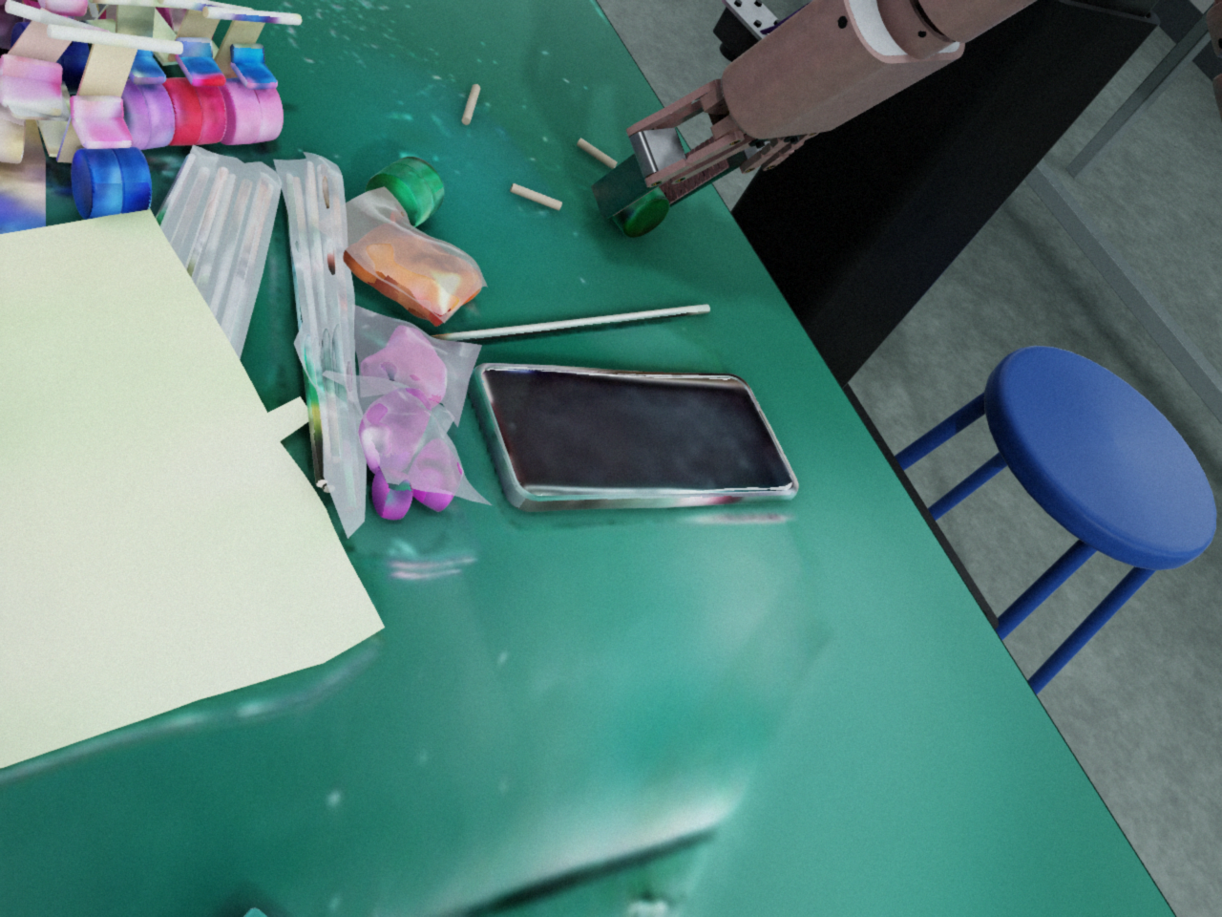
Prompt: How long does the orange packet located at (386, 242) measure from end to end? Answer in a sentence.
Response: In real life, the orange packet located at (386, 242) is about 7.3 centimetres long.

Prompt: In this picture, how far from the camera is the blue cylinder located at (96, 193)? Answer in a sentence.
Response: Looking through the camera, the blue cylinder located at (96, 193) is about 51.1 centimetres away.

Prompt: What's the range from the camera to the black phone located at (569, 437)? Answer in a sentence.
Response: Seen from the camera, the black phone located at (569, 437) lies at a depth of 56.4 centimetres.

